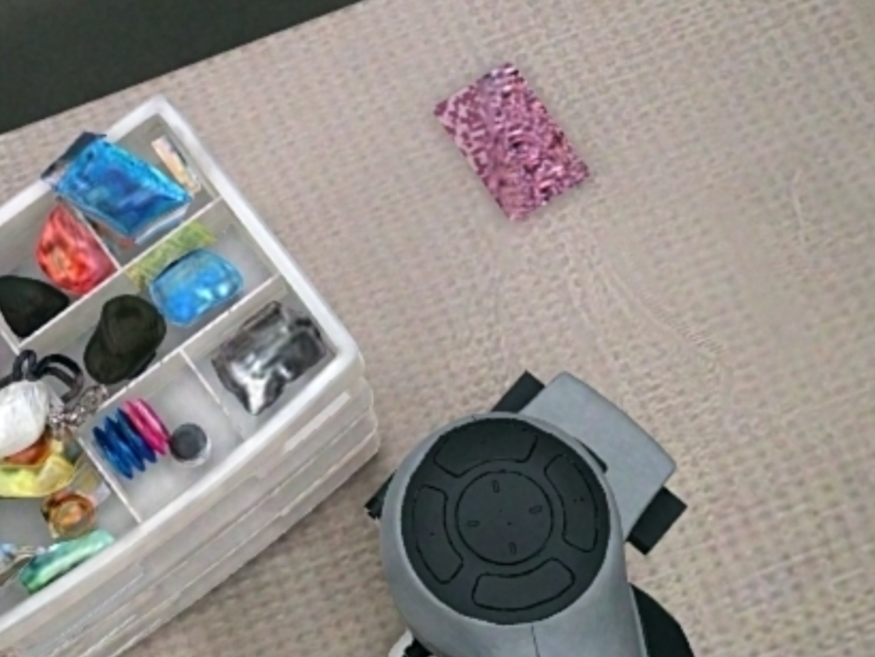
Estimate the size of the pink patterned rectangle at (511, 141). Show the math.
Physical size ~ 8.8 cm
Edge pixels: (470, 83), (552, 199)
Size in the image = sqrt((552 - 470)**2 + (199 - 83)**2) = 142 px
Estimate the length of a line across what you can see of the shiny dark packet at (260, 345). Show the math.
Physical size ~ 3.6 cm
Edge pixels: (241, 324), (293, 381)
Size in the image = sqrt((293 - 241)**2 + (381 - 324)**2) = 77 px
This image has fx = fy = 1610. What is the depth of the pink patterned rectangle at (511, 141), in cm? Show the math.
Distance from the camera = focal length * physical size / size in the image = 1610 * 8.8 / 142 = 99.8 cm
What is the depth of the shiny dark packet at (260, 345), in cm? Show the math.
Distance from the camera = focal length * physical size / size in the image = 1610 * 3.6 / 77 = 75.3 cm
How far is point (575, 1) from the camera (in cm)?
100.2
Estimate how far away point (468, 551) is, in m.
0.529
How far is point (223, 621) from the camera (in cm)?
89.7
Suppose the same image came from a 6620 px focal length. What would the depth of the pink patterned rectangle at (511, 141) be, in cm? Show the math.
Distance from the camera = focal length * physical size / size in the image = 6620 * 8.8 / 142 = 410.3 cm
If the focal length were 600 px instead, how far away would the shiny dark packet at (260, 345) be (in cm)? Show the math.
Distance from the camera = focal length * physical size / size in the image = 600 * 3.6 / 77 = 28.1 cm
